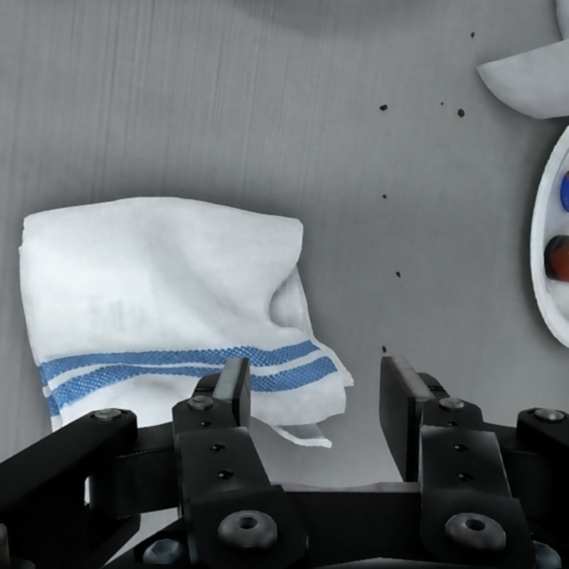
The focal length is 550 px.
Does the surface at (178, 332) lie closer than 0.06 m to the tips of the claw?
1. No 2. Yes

1

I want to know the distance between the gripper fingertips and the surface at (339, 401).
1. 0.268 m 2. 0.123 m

2

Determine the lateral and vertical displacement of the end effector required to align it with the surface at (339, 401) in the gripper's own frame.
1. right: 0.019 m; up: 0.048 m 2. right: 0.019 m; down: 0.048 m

2

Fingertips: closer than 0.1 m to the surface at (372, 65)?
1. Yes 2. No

2

